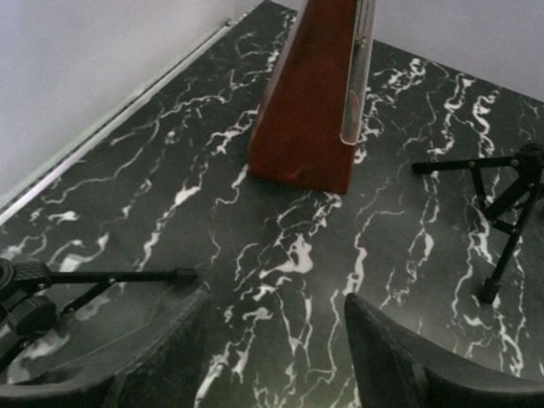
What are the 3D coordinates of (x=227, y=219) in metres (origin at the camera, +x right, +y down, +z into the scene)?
(-0.041, 0.015, 0.339)

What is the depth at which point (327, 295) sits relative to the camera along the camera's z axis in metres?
0.304

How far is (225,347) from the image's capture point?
27.3cm

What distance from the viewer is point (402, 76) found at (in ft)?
1.665

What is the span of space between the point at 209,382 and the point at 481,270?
264 millimetres

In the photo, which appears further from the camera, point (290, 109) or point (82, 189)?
point (82, 189)

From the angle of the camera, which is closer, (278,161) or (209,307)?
(209,307)

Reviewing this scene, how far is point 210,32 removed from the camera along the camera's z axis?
23.33 inches

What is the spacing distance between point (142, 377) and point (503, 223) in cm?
33.7

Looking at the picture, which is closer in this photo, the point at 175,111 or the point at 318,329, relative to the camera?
the point at 318,329

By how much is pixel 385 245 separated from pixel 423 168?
4.18 inches

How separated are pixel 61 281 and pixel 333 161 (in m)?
0.233

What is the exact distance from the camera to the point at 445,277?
0.324m

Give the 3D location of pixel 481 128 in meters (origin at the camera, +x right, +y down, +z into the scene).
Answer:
(0.278, -0.100, 0.457)

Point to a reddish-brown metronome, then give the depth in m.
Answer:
[286,116], 0.309 m

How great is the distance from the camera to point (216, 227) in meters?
0.333

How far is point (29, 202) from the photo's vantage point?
330mm

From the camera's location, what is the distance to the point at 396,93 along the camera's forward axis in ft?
1.585
